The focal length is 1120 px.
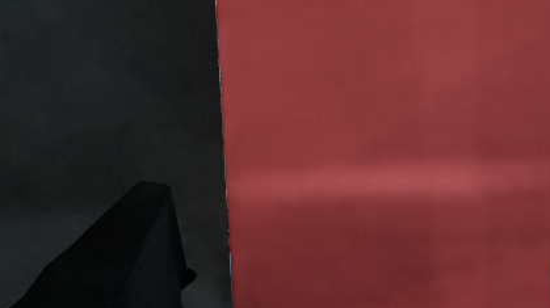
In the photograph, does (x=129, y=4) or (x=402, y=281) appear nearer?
(x=402, y=281)

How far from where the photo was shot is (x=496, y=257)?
0.108 m

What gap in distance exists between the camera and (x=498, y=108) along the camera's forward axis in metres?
0.099

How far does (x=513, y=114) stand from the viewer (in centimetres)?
10.0

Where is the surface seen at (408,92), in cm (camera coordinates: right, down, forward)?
(1.2, -0.5, 9.9)

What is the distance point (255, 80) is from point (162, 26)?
8.8 cm

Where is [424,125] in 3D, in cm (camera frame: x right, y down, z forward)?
(1.3, -0.3, 10.0)

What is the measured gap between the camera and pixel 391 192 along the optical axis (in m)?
0.104

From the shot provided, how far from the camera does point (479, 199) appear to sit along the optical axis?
0.343ft

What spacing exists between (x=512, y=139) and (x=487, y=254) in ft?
0.043

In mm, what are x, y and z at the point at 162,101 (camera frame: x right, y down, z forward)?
(-19, -9, 191)

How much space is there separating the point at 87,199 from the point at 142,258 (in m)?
0.075

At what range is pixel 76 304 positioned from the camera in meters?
0.118

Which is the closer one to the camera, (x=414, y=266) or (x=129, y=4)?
(x=414, y=266)

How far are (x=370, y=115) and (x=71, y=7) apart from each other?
9.4cm

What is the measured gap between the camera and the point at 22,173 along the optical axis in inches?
7.84

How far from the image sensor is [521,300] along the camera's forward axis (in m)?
0.111

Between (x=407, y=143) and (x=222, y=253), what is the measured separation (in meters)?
0.111

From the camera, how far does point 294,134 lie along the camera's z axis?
0.101 m
